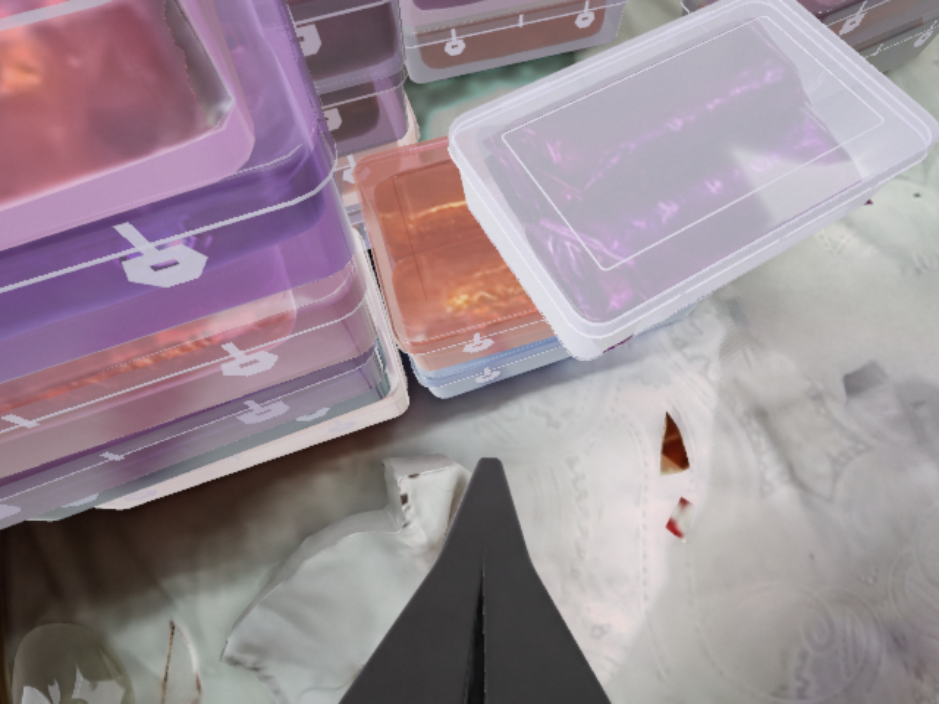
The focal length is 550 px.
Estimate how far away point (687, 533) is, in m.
0.260
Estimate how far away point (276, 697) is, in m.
0.236
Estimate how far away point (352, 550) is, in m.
0.222
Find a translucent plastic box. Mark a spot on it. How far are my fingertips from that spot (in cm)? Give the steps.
Where the fingertips would meet: at (490, 474), depth ≈ 12.4 cm
Translucent plastic box: at (602, 170), depth ≈ 19.3 cm
Forward = object depth - fingertip depth = 19.3 - 12.4 = 6.9 cm
Right of the fingertips ≈ 3.7 cm
Down from the fingertips ≈ -9.2 cm
Straight-line distance = √(forward² + right² + down²) = √(6.9² + 3.7² + (-9.2)²) = 12.1 cm
